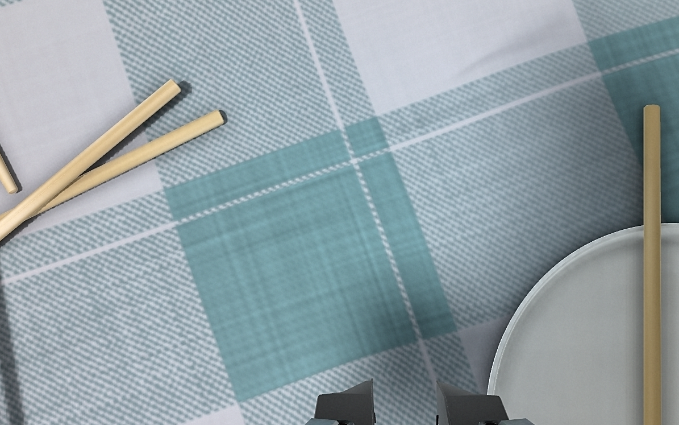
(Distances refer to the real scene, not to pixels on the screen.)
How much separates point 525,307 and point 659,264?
43 mm

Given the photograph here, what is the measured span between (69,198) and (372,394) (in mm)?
130

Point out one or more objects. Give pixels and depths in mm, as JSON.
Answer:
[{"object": "wooden chopstick", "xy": [76, 168], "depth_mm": 267}]

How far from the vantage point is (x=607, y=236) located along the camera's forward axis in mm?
269

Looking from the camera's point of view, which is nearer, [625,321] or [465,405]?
[465,405]

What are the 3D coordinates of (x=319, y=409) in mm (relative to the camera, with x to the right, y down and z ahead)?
(-4, 42, 185)

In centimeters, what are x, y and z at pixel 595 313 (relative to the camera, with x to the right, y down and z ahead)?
(8.1, 3.2, 27.5)

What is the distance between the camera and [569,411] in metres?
0.270

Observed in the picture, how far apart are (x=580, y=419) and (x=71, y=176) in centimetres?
17.5

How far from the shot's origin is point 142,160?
0.900 feet

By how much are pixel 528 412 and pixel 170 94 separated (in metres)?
0.150

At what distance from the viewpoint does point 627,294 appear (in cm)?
27.6

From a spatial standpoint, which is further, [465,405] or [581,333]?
[581,333]

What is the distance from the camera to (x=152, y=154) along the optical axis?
27.4cm

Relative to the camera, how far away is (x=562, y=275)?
0.904ft

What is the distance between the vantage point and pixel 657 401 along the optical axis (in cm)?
25.8

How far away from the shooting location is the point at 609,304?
275 mm
